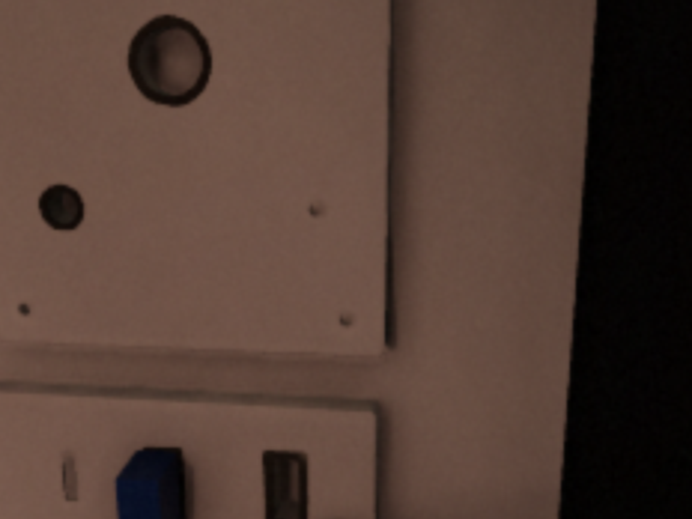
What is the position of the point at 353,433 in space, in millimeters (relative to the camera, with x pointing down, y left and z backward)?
(47, -1, -202)

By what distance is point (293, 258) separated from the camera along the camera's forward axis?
0.631ft

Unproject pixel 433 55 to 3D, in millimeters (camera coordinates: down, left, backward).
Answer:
(-51, -21, -187)

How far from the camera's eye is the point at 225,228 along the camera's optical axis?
7.56 inches

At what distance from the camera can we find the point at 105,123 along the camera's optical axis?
0.188m

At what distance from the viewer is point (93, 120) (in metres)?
0.188

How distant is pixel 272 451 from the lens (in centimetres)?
20.5

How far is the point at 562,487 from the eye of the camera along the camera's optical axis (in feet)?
0.713

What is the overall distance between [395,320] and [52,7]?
4.75 inches

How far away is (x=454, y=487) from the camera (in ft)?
0.699

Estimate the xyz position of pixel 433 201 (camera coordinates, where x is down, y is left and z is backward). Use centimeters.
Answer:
(-1.5, -2.2, -19.5)

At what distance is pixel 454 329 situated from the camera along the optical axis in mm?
203

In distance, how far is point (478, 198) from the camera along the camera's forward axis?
19.4 centimetres
